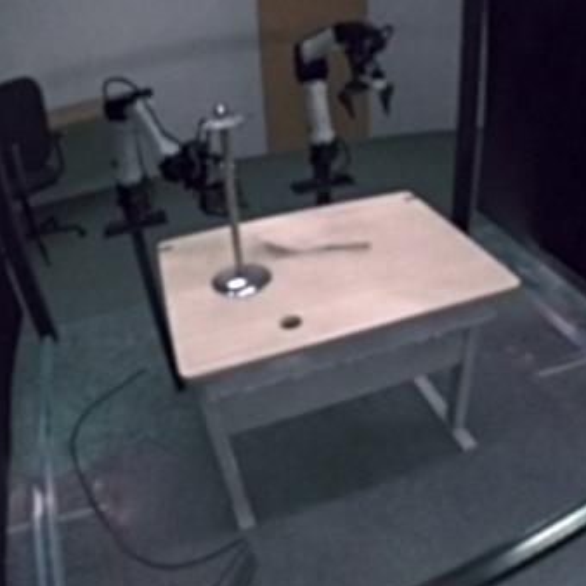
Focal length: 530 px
The actual distance between the point at (x=423, y=306) and the utensil stand at (x=247, y=281) is close to 0.42m.
Measured from the camera, the utensil stand at (x=247, y=281) is 1.25m away.
The camera sees the point at (x=359, y=77) at a depth of 1.29m.
Weighing the point at (x=264, y=351) against the point at (x=181, y=243) for camera distance, the nearer is the point at (x=264, y=351).
The range from the camera to the point at (x=423, y=306) is 1.13m.
A string stretched from the point at (x=347, y=39) to the point at (x=264, y=351) would measure 0.84m.
